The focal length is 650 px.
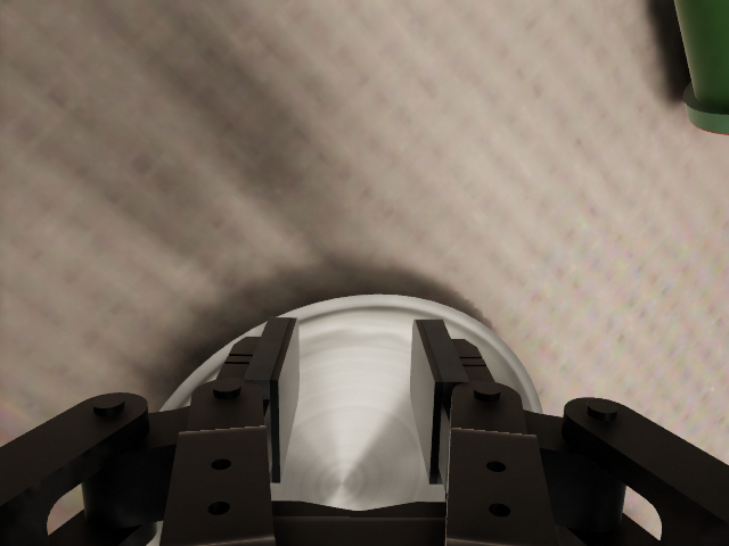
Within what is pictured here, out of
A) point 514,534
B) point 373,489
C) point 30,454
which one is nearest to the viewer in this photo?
point 514,534

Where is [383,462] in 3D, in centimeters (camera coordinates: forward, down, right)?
(22.2, 6.5, 0.6)

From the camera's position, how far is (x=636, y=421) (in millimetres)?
106

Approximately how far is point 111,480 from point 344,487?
127mm

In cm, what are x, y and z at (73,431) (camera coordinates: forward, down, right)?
(9.9, 2.4, -4.5)

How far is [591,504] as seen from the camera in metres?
0.107

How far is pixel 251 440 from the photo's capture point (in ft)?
0.290

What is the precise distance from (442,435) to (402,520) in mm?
40

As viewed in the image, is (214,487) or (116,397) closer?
(214,487)

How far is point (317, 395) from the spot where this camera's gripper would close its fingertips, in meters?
0.058

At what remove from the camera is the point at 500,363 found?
8.32 inches

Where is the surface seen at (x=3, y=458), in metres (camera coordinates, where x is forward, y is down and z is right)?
(0.092, 0.026, -0.051)

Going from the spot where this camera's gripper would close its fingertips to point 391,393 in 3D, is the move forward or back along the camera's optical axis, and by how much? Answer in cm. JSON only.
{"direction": "forward", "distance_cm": 6.3}

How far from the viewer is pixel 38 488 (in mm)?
87

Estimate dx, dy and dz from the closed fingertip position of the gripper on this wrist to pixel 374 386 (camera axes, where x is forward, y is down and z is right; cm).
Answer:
(6.0, 1.5, 0.5)

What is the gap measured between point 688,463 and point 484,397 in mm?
32

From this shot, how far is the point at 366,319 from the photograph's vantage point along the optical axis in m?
0.198

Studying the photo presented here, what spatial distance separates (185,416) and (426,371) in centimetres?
4.8

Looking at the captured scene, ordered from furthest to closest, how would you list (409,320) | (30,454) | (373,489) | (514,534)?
(373,489) → (409,320) → (30,454) → (514,534)

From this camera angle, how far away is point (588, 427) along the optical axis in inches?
4.08

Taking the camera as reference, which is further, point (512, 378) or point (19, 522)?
point (512, 378)

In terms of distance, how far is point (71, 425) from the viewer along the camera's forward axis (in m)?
0.101

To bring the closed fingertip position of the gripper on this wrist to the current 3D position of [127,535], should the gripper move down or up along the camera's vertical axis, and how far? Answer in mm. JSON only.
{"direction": "down", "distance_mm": 21}

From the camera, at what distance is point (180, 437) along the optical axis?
0.291ft
